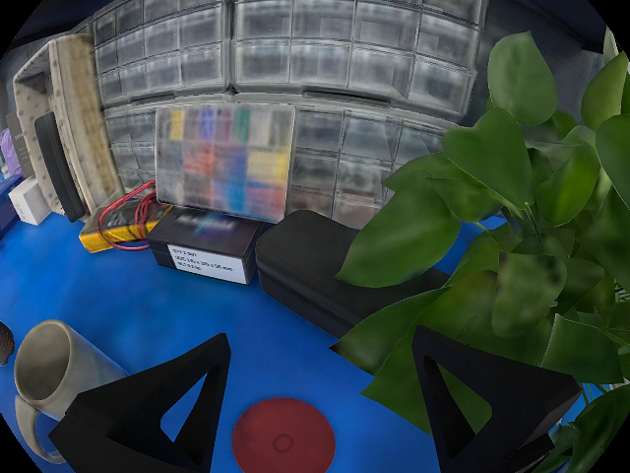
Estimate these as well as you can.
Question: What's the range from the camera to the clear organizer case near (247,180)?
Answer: 27 centimetres.

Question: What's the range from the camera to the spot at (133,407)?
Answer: 4 centimetres.

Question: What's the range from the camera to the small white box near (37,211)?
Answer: 31 centimetres.

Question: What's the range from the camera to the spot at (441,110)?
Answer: 23 centimetres.

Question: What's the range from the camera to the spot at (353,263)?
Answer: 18 centimetres.

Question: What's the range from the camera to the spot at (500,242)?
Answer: 17 centimetres.

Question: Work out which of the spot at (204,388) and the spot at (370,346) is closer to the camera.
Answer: The spot at (204,388).

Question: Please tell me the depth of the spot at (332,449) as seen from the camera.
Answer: 15 centimetres.

